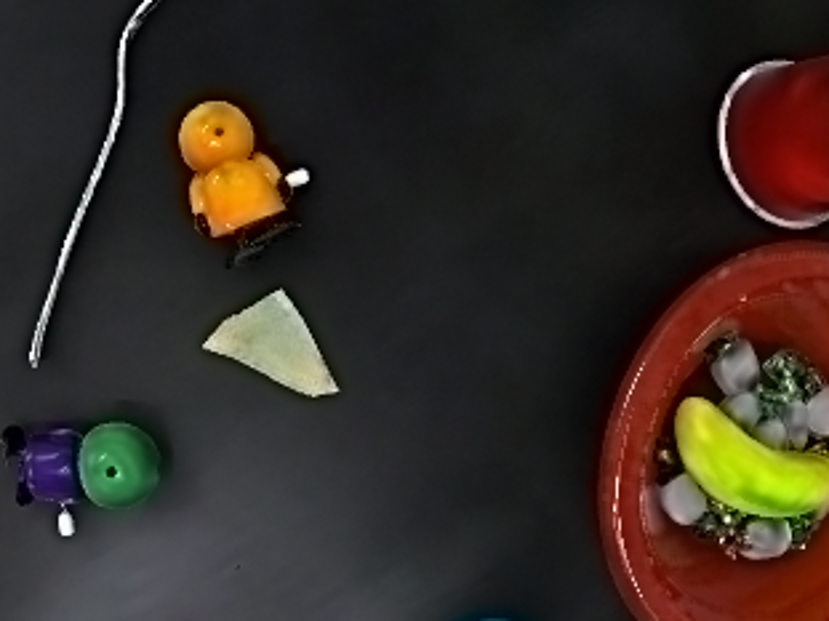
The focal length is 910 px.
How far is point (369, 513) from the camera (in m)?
0.367
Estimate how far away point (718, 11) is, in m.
0.377
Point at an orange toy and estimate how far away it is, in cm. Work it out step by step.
Pixel: (225, 179)
Edges: (186, 115), (282, 240)
Size in pixels = √((282 - 186)² + (240 - 115)²) = 158 px
True size ≈ 6.2 cm
Depth = focal length × true size / size in pixels = 910 × 6.2 / 158 = 35.7 cm
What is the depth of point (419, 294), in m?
0.371
